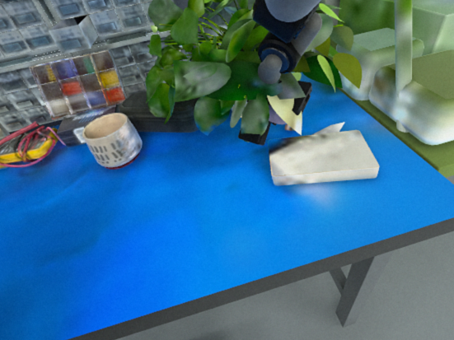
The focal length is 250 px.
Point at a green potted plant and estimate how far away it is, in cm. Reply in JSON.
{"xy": [241, 40], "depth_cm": 35.2}
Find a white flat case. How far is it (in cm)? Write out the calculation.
Position in the image: (336, 151)
Opposite edges: (269, 157), (369, 149)
Size in the image = sqrt((369 - 269)**2 + (157 - 149)**2) = 100 px
Physical size ~ 18.1 cm
Depth = focal length * physical size / size in the image = 250 * 18.1 / 100 = 45.2 cm
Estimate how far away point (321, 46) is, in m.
0.508
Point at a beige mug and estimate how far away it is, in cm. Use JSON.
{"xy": [110, 143], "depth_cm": 50.8}
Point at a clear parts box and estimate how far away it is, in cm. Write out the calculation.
Position in the image: (61, 82)
Opposite edges: (40, 93), (119, 74)
Size in the image = sqrt((119 - 40)**2 + (93 - 74)**2) = 81 px
Physical size ~ 19.6 cm
Depth = focal length * physical size / size in the image = 250 * 19.6 / 81 = 60.5 cm
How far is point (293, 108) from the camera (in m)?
0.413
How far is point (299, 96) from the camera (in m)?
0.384
